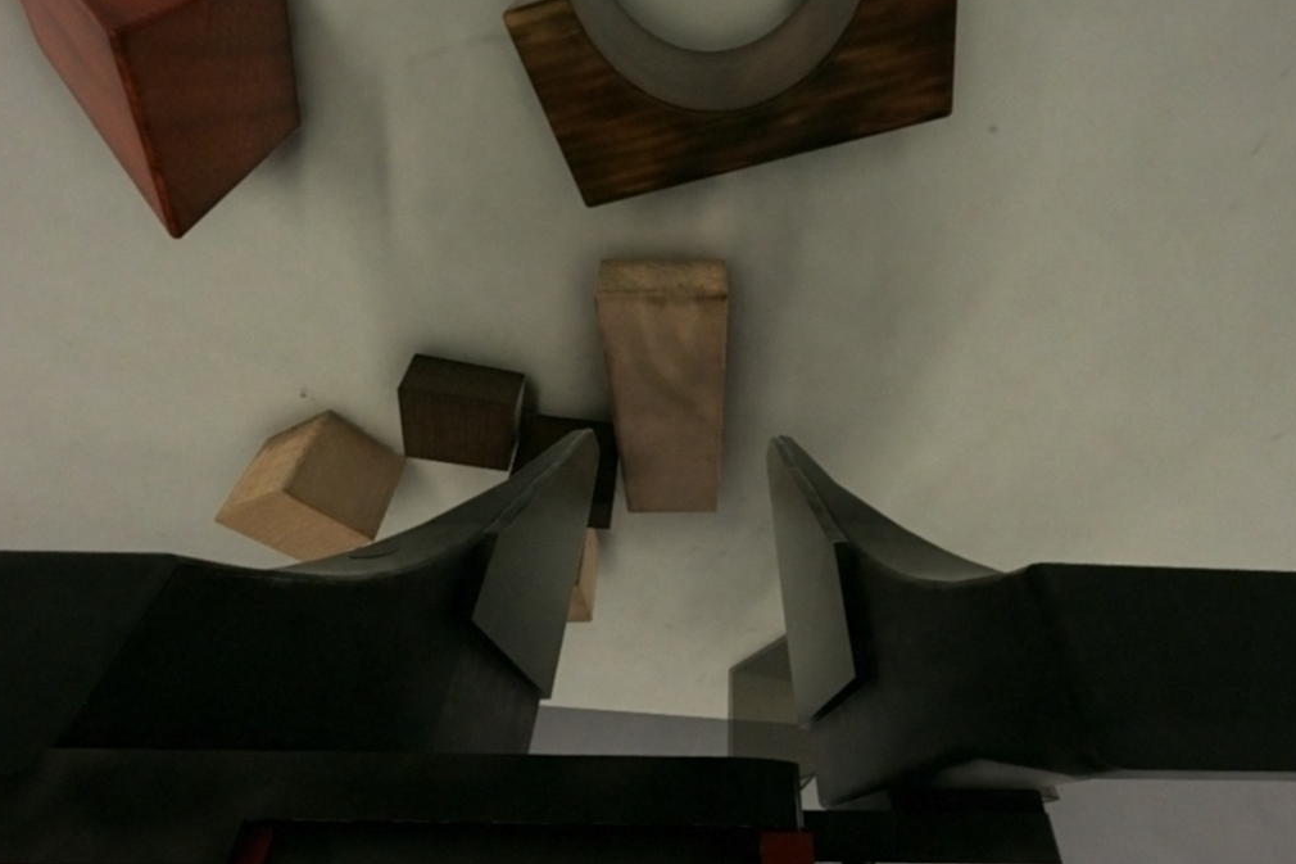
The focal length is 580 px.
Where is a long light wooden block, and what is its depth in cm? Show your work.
Location: (661, 344)
Edges: (608, 386), (723, 386)
Size in the image = 723 − 608 = 115 px
Real size ≈ 3.0 cm
Depth = focal length × real size ÷ size in the image = 580 × 3.0 ÷ 115 = 15.1 cm
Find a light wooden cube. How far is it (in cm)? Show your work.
Location: (317, 484)
Edges: (279, 551), (359, 428)
Size in the image = √((359 − 279)² + (551 − 428)²) = 147 px
Real size ≈ 4.2 cm
Depth = focal length × real size ÷ size in the image = 580 × 4.2 ÷ 147 = 16.6 cm
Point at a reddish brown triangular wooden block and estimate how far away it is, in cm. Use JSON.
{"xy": [167, 1], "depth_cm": 7.6}
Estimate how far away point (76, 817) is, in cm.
3.0
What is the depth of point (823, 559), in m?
0.09
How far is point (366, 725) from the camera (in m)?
0.06
